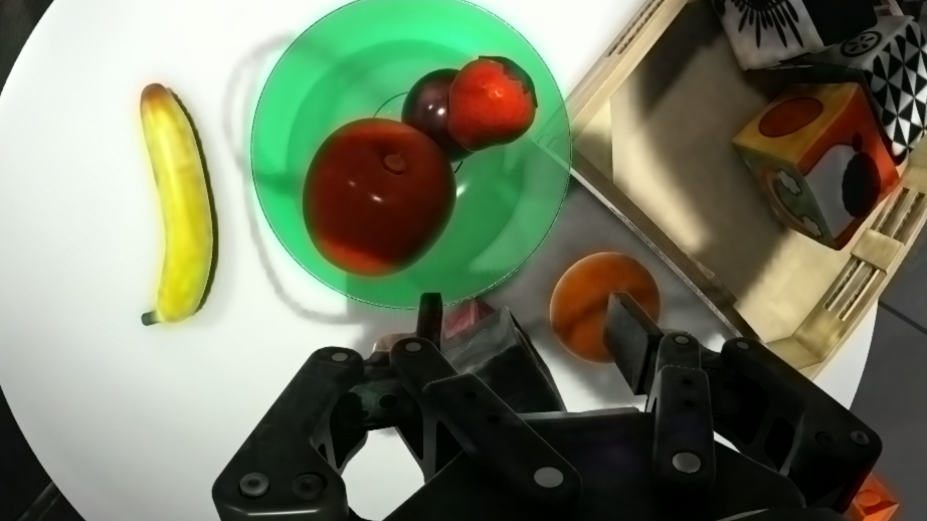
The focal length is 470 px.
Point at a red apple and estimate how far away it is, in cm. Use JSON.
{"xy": [370, 191], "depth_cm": 19.1}
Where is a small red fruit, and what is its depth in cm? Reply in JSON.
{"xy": [503, 116], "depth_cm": 19.8}
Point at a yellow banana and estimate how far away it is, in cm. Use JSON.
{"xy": [191, 268], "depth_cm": 28.3}
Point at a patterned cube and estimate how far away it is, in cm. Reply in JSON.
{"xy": [808, 153], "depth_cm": 20.1}
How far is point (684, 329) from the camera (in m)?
0.323
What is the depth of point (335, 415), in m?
0.112
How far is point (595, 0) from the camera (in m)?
0.258
